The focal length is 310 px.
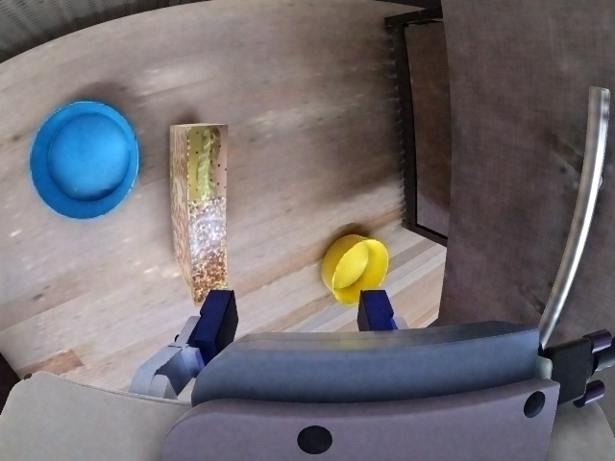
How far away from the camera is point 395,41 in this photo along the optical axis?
411 millimetres

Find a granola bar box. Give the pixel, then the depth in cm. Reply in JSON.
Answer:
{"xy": [206, 202], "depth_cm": 24.6}

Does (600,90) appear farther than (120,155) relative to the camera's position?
No

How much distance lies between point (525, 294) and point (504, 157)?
0.304 ft

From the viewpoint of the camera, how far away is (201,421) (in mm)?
45

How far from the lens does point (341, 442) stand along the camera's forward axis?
4.4 centimetres

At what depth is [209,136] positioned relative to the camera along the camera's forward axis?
0.753ft

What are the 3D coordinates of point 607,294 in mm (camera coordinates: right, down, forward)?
(169, 36, 114)

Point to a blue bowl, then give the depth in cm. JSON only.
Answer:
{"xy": [106, 160], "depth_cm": 28.3}

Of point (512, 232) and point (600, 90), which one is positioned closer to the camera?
point (600, 90)

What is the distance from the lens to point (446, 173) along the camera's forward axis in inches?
17.20

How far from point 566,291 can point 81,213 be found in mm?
392

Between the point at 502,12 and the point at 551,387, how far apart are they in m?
0.18

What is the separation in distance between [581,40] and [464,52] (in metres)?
0.07

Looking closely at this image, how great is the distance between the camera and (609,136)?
3.69 inches

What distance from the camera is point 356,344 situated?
0.06 m

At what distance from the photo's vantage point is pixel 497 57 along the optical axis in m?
0.13

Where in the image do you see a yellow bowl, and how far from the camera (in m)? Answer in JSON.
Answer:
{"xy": [341, 269], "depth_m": 0.520}

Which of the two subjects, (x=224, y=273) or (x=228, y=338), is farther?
(x=224, y=273)

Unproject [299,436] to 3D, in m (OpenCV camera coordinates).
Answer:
(-0.001, 0.034, 0.044)
